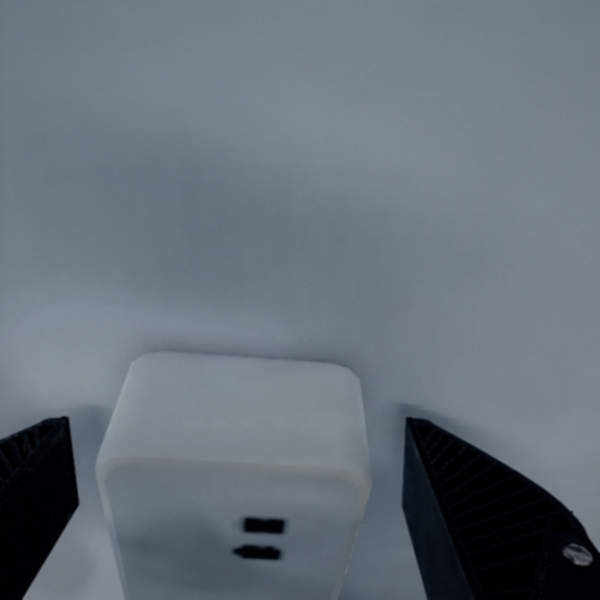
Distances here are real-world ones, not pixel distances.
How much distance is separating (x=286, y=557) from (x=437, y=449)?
0.048 metres

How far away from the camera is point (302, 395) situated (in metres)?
0.127

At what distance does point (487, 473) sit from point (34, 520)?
0.323ft

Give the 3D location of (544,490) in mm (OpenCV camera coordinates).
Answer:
(48, 38, 105)

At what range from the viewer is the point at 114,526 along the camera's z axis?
0.409 ft

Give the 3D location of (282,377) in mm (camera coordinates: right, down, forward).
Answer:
(-4, 19, 131)

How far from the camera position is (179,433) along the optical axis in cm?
11.4

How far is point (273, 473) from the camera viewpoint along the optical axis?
0.112 metres

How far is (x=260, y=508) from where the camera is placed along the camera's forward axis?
120 millimetres

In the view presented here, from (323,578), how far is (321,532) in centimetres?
2.3

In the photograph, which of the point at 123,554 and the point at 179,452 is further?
the point at 123,554

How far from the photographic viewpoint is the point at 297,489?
0.379ft

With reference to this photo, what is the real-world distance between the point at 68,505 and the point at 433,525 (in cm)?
9.0

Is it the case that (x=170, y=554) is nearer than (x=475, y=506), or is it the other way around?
(x=475, y=506)

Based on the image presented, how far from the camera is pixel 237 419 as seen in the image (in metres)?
0.119

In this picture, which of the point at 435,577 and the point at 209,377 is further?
the point at 209,377

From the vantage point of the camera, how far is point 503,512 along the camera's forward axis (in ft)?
0.325
